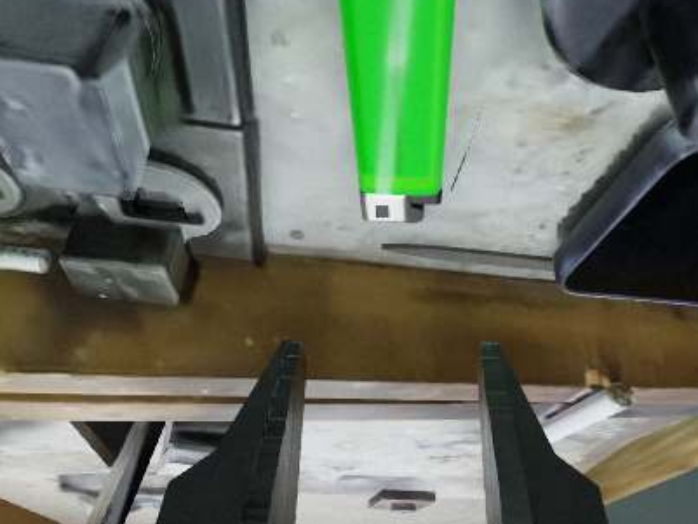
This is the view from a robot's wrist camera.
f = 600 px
depth at the cigarette at pixel 571,416 (cm) = 20
measured depth of point 665,282 (cm) = 18
est. distance point 665,282 to the cigarette at pixel 571,416 (cm) = 6
point 533,514 distance from point 103,150 (cm) = 10
